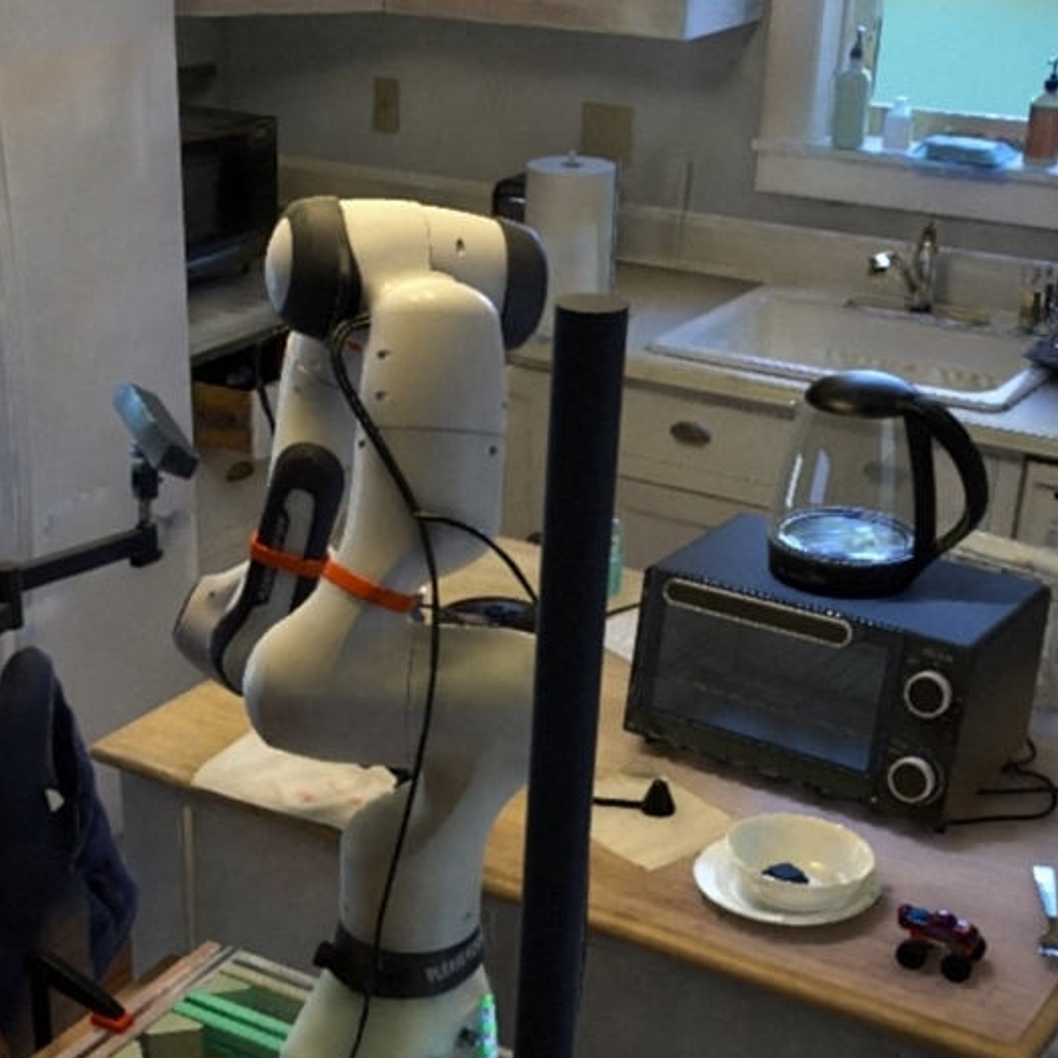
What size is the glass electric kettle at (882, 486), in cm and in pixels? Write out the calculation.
True size: about 21.5 cm
Edge pixels: (857, 599), (906, 383)
Size in the image = sqrt((906 - 857)^2 + (599 - 383)^2) = 221 px
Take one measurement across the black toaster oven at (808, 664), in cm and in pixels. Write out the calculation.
True size: about 41.2 cm
Edge pixels: (636, 624), (1029, 717)
Size in the image = sqrt((1029 - 636)^2 + (717 - 624)^2) = 404 px
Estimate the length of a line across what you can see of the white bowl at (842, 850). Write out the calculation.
True size: about 13.4 cm
Edge pixels: (733, 862), (875, 862)
Size in the image = 875 - 733 = 142 px
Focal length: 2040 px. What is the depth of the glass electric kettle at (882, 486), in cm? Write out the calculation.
Distance = focal length * true size / size in the image = 2040 * 21.5 / 221 = 198.5 cm
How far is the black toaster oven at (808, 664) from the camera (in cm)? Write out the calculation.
Distance = focal length * true size / size in the image = 2040 * 41.2 / 404 = 208.0 cm
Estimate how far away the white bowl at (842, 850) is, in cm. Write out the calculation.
Distance = focal length * true size / size in the image = 2040 * 13.4 / 142 = 192.5 cm
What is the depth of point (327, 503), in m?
1.701
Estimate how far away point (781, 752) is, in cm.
208.0
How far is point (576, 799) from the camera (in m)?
1.059
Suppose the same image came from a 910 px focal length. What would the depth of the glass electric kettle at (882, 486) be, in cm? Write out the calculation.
Distance = focal length * true size / size in the image = 910 * 21.5 / 221 = 88.5 cm
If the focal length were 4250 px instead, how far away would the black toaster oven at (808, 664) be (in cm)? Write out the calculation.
Distance = focal length * true size / size in the image = 4250 * 41.2 / 404 = 433.4 cm
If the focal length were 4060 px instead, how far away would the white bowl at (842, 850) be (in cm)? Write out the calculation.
Distance = focal length * true size / size in the image = 4060 * 13.4 / 142 = 383.1 cm
